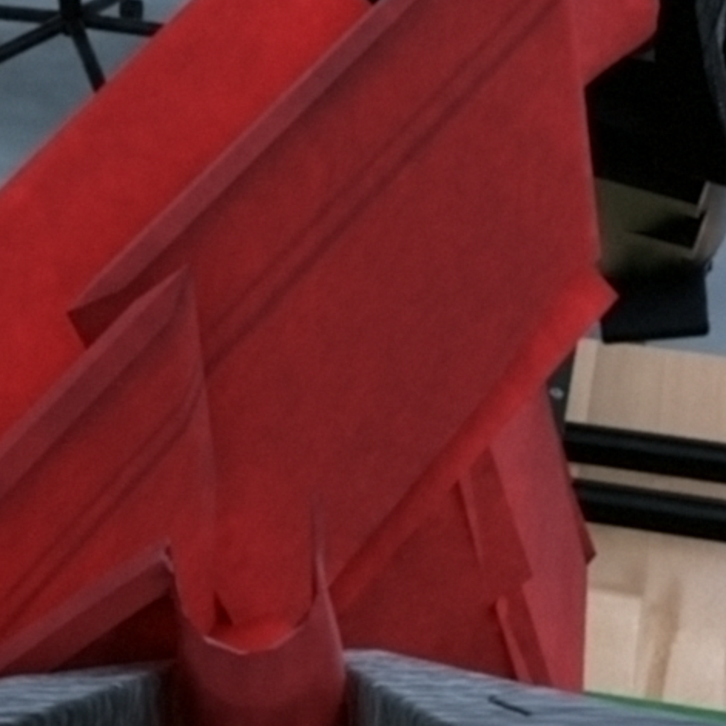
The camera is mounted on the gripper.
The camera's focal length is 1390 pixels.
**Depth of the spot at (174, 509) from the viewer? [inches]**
Its depth is about 6.0 inches.

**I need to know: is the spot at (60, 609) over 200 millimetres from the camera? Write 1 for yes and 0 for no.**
0

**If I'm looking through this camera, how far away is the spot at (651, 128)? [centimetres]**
Roughly 34.8 centimetres.

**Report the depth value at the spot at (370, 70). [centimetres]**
Close to 15.9 centimetres.

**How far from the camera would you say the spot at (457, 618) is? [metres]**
I'd estimate 0.308 metres.

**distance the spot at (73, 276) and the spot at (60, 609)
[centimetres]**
Best guess: 9.9 centimetres.

